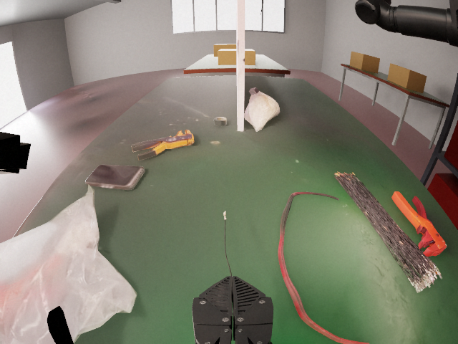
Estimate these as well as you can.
**Question:** What's the lateral misalignment of the wire @ x=306, y=320 relative to the jaws? Give it in centimeters. Leave out the unit. Positive means right.
**Answer:** +9.2

**Question:** What's the lateral misalignment of the black phone @ x=110, y=178 relative to the jaws? Give it in centimeters. Leave out the unit. Count right as positive.
**Answer:** -27.0

**Question:** In the wrist image, what vertical offset does the wire @ x=306, y=320 have from the end effector's pointing axis? Give it in centimeters. Leave out the unit. Count down as positive.
**Answer:** +6.8

**Question:** What is the remaining forward travel for the fingers to reach the wire @ x=306, y=320? Give it in centimeters. Leave out the unit.
**Answer:** 2.3

**Question:** After a 30 cm push forward along its pointing axis, is the end effector still shy of the black phone @ x=110, y=178? Write 1 for yes and 0 for no.
**Answer:** 0

